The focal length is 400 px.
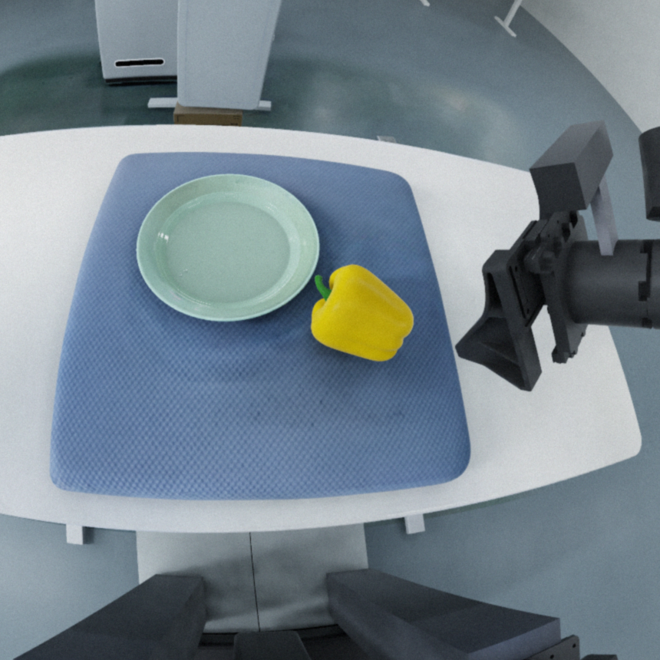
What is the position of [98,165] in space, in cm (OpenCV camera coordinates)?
(-35.9, -24.9, 51.6)

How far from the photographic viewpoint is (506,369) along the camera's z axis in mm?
277

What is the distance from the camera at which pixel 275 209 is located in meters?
0.464

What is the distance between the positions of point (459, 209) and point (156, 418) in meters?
0.547

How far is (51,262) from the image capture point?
0.434m

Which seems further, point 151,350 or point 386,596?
point 386,596

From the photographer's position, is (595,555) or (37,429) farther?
(595,555)

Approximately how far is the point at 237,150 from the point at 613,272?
558 mm

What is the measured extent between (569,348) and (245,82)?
1646mm

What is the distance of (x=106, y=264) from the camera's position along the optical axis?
0.397 meters

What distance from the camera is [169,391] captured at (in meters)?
0.356

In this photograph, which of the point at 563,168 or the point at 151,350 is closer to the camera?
the point at 563,168

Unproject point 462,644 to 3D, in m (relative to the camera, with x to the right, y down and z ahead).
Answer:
(0.154, 0.382, 0.367)

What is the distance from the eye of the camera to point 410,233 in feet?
1.662

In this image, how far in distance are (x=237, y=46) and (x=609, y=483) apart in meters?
2.416

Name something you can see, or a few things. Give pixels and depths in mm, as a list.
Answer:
- yellow pepper (351, 324): 348 mm
- green plate (218, 255): 426 mm

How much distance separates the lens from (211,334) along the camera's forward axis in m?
0.390

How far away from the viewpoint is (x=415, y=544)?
119.2 cm
